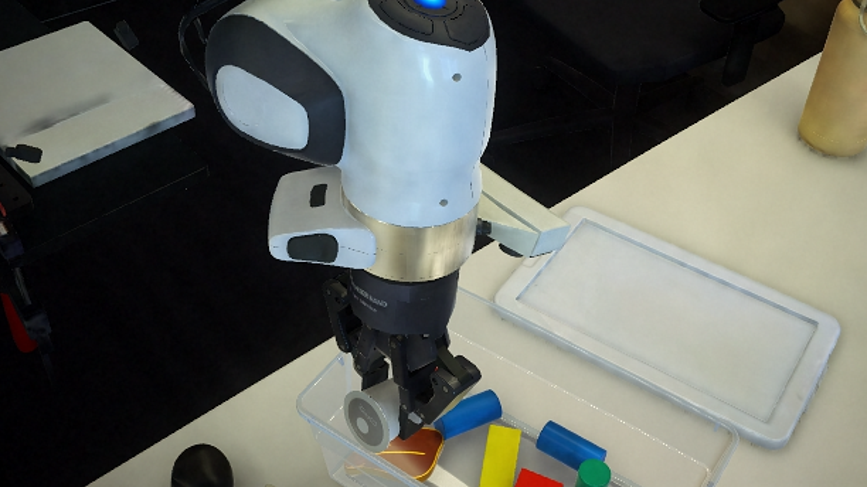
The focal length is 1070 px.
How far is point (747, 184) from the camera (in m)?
1.340
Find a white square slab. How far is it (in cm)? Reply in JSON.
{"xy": [98, 102], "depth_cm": 110.6}
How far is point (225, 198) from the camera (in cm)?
235.6
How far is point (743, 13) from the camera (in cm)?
193.1
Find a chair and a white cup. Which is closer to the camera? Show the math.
Chair: at (616, 17), depth ≈ 209.7 cm
White cup: at (361, 407), depth ≈ 77.9 cm
Compare the depths: 77.9 < 209.7
Answer: white cup
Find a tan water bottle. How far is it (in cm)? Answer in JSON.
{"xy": [859, 61], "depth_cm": 130.1}
